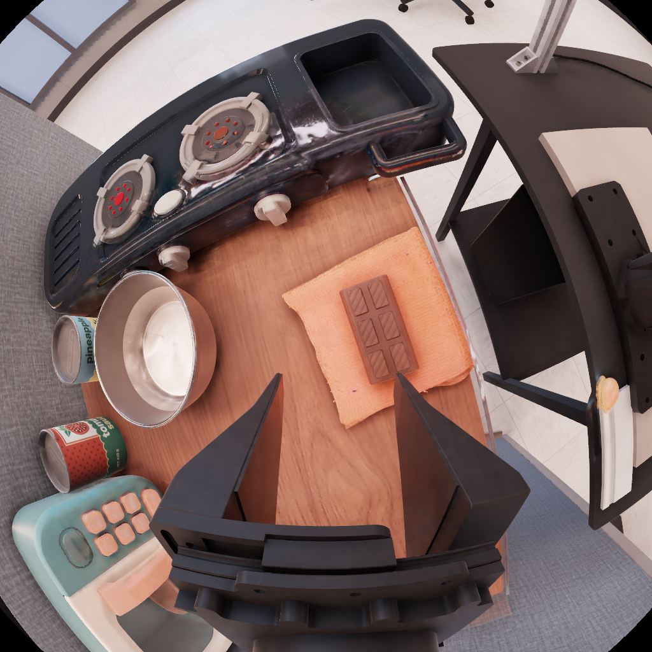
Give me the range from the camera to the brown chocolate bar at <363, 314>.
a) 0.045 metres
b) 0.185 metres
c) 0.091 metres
b)
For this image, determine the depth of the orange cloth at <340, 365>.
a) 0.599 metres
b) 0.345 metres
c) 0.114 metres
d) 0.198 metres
d)
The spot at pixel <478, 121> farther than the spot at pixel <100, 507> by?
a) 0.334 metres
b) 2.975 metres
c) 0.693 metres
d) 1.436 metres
c)
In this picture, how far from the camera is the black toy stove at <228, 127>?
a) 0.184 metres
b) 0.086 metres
a)
